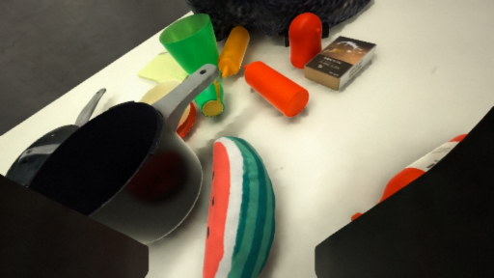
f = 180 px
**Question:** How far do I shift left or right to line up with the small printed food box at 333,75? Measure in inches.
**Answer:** 4.2 in to the right

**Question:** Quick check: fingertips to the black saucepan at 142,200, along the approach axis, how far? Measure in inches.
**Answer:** 1.7 in

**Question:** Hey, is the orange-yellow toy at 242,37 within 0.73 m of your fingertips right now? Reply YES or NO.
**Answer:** YES

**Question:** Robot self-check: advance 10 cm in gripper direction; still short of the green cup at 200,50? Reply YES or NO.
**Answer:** YES

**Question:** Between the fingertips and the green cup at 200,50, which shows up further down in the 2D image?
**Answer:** the fingertips

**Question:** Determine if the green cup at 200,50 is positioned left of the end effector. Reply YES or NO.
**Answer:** YES

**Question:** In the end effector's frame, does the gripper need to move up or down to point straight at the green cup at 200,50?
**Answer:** up

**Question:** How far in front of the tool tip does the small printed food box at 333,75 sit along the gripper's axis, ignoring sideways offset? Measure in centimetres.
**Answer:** 12.9 cm

